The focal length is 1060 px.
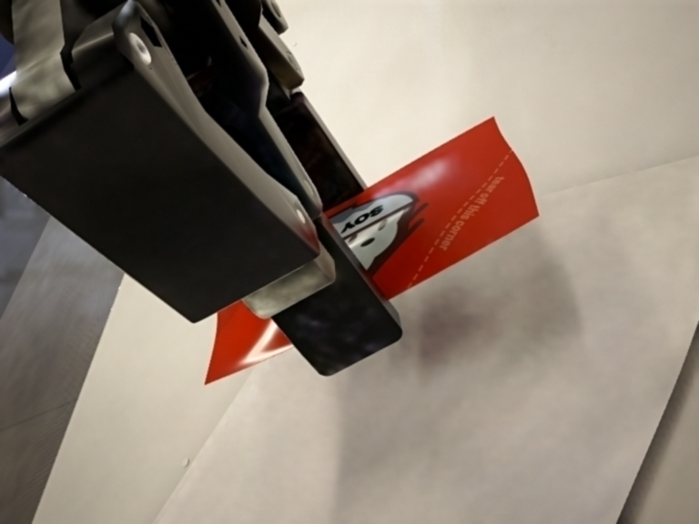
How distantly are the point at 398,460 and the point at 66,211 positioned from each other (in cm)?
10.5

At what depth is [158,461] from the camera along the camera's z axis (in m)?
0.293

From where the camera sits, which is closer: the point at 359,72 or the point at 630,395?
the point at 630,395

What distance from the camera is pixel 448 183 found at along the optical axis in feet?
0.819

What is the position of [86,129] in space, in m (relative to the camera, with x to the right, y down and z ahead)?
(-0.038, -0.019, 0.152)

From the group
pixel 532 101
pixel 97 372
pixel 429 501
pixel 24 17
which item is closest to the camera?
pixel 24 17

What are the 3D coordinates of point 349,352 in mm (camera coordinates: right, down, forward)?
(0, 20, 234)

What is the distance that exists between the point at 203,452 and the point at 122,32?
15.5cm

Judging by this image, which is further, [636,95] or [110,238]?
[636,95]

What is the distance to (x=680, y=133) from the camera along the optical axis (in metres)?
0.271

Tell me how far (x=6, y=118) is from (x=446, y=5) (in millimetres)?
277

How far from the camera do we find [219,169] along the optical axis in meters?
0.165

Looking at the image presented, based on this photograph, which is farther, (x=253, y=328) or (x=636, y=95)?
(x=636, y=95)

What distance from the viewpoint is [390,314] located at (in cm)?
23.0

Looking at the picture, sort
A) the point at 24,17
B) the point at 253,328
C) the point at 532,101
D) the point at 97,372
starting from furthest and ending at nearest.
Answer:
the point at 97,372 > the point at 532,101 > the point at 253,328 > the point at 24,17

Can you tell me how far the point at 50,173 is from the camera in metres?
0.157

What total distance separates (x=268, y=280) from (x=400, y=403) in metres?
0.074

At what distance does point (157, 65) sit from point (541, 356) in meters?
0.117

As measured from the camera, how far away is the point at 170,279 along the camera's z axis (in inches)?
7.15

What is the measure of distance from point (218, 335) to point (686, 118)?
5.18 inches

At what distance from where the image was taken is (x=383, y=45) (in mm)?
409

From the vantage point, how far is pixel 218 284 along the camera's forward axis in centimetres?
18.6

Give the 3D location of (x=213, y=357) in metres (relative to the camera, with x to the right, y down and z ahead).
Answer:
(-0.032, 0.023, 0.249)
